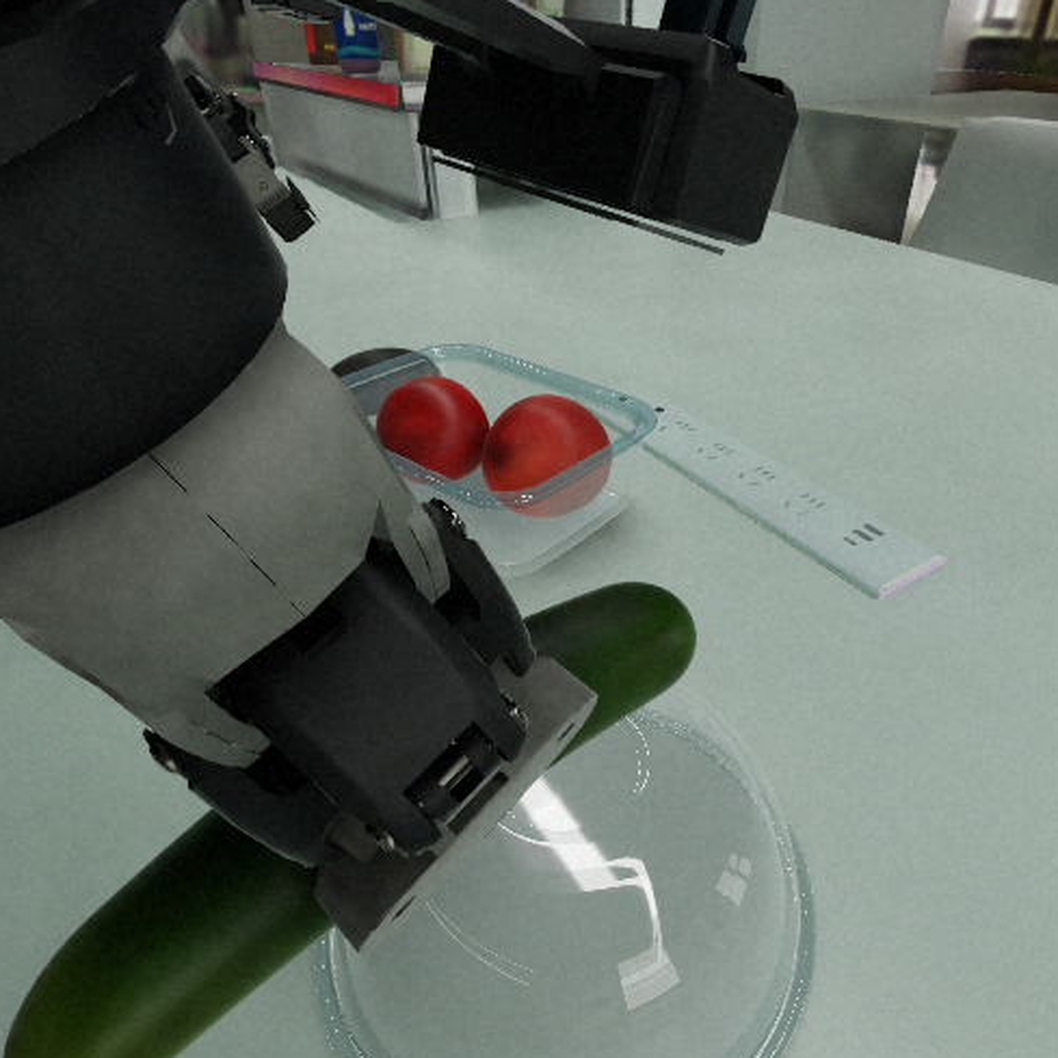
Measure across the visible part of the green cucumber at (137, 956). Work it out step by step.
True size ≈ 2.9 cm
Edges: (97, 908), (203, 1035)
Size in pixels = √((203 − 97)² + (1035 − 908)²) = 165 px
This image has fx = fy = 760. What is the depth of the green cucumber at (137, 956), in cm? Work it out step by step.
Depth = focal length × true size / size in pixels = 760 × 2.9 / 165 = 13.4 cm
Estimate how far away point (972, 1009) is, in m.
0.24
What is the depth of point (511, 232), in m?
1.05
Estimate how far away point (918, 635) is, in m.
0.38
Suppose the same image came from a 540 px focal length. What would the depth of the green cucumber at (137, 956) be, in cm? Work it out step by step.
Depth = focal length × true size / size in pixels = 540 × 2.9 / 165 = 9.5 cm
